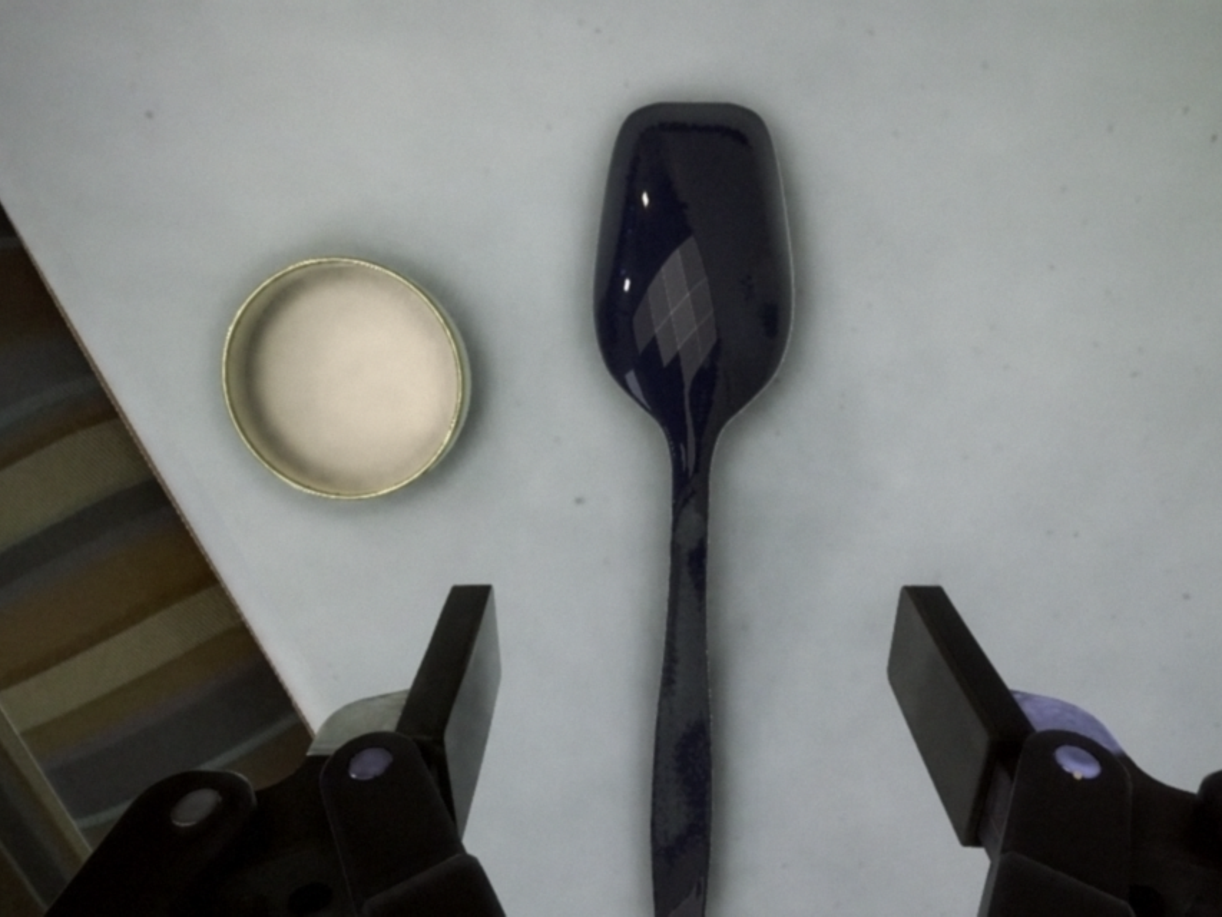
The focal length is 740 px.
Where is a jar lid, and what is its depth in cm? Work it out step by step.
Location: (315, 353)
Edges: (222, 378), (471, 378)
Apparent size = 471 − 222 = 249 px
Real size ≈ 6.8 cm
Depth = focal length × real size ÷ apparent size = 740 × 6.8 ÷ 249 = 20.2 cm
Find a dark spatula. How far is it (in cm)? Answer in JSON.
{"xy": [676, 348], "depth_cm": 18.4}
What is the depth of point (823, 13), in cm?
19.6
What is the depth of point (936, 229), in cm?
20.4
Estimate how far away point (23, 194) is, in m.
0.20
